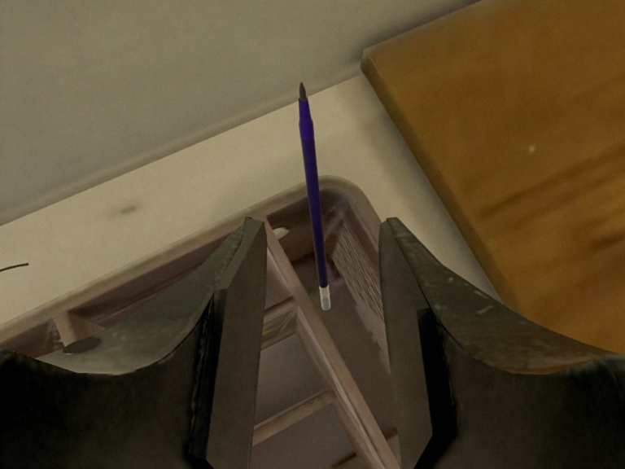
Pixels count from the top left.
[request] From where the camera is, is the pen refill at <310, 168> the more distant one compared to the surface at <480, 314>? Reply YES or NO.
[reply] YES
[request] Which is the far one, the surface at <86, 309> or the surface at <243, 244>?
[reply] the surface at <86, 309>
[request] how far away is the surface at <363, 195> from the camera in this shot
[reply] 0.183 m
[request] Guess how far the surface at <237, 260> is from the lens.
[reply] 0.112 m
[request] how far away is the surface at <382, 400> from the camera in this shot
[reply] 0.241 m
[request] please estimate depth for the surface at <334, 365>
[reply] 0.165 m
